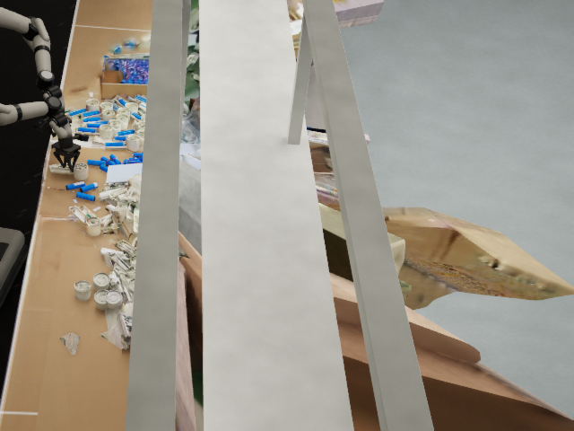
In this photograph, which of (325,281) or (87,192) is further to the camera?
(87,192)

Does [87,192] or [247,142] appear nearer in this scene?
[247,142]

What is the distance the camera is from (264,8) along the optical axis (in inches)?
175.12

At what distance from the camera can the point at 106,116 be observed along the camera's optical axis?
196.11 inches

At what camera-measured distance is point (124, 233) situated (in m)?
4.361

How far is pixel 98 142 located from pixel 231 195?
1656 mm

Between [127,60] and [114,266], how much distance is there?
150.1cm

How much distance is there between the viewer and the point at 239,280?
9.980 feet

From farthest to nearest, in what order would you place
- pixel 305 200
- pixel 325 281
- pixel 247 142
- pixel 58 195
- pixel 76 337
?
1. pixel 58 195
2. pixel 76 337
3. pixel 247 142
4. pixel 305 200
5. pixel 325 281

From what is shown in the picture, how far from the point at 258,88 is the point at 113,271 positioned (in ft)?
2.784

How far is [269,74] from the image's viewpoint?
4006 millimetres

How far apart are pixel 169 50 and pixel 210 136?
0.699 meters

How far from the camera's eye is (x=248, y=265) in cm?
310.1

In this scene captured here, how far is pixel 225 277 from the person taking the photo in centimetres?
304.4

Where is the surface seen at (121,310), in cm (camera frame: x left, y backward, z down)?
(56.6, -396.0, 32.3)

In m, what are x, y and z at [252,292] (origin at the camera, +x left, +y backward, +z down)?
(0.090, -3.008, 0.199)

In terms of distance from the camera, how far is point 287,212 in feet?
10.918
